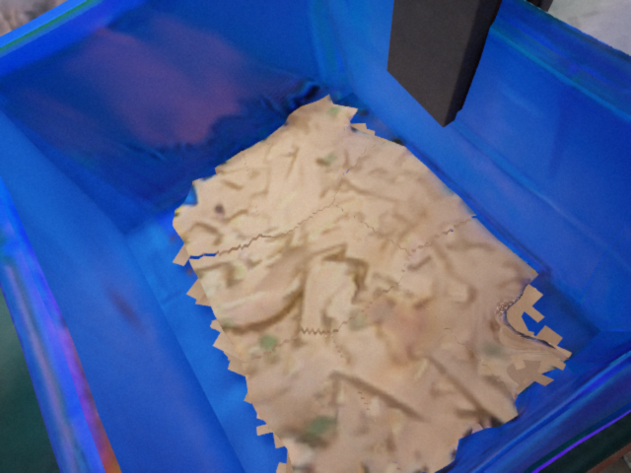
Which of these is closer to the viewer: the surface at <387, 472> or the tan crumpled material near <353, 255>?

The surface at <387, 472>.

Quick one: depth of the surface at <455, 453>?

12.3 cm.

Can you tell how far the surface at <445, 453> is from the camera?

12.3 cm.

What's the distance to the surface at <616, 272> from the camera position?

11.8 cm.

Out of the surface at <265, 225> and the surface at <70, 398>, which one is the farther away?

The surface at <265, 225>.

